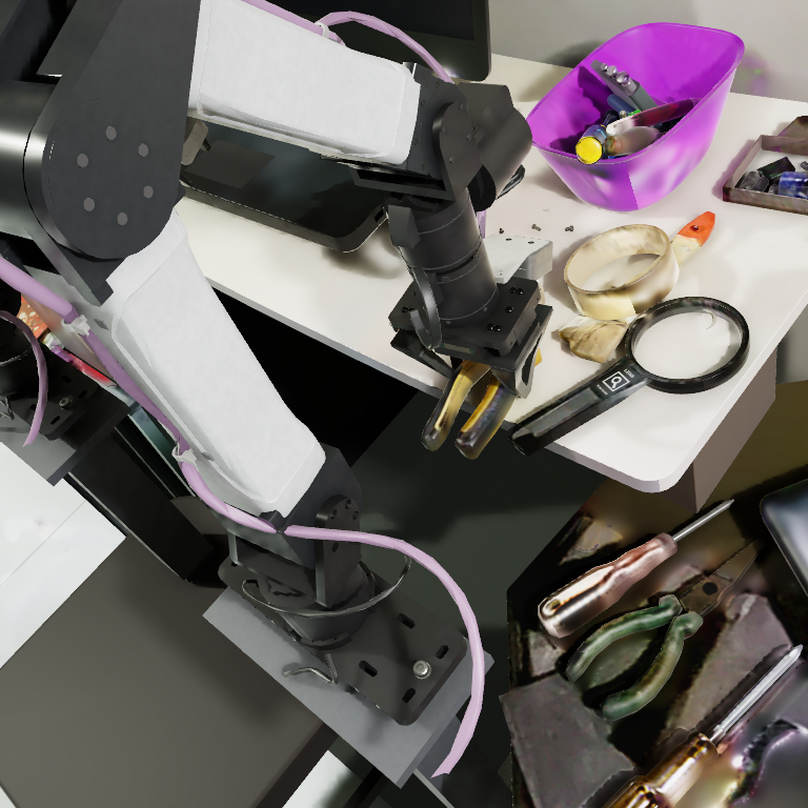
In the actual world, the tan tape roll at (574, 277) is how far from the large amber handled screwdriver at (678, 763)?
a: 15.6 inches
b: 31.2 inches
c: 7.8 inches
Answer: a
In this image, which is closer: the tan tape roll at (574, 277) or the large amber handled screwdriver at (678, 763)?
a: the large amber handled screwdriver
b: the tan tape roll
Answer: a
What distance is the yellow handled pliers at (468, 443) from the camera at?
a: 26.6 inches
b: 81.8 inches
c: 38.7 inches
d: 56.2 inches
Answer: a
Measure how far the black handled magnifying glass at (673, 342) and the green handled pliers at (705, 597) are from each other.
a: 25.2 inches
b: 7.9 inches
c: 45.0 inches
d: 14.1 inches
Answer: b
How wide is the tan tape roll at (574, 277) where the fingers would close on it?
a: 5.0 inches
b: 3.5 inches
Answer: b
